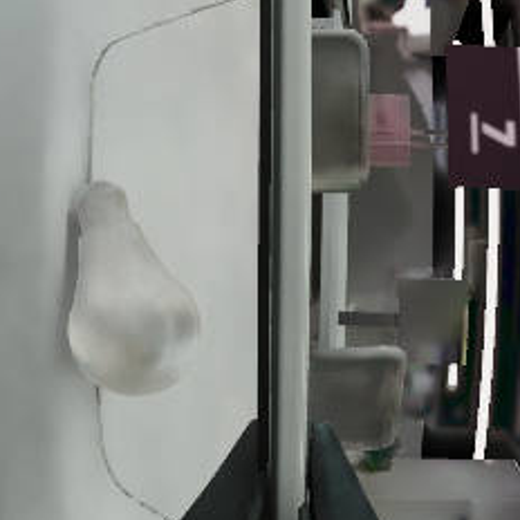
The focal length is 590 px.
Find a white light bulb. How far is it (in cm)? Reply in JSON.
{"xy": [140, 344], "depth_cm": 25.1}
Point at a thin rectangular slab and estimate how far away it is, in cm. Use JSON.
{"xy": [279, 393], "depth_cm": 6.7}
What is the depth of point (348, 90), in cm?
148.8
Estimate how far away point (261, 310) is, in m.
0.075
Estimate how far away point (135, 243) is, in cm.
27.3
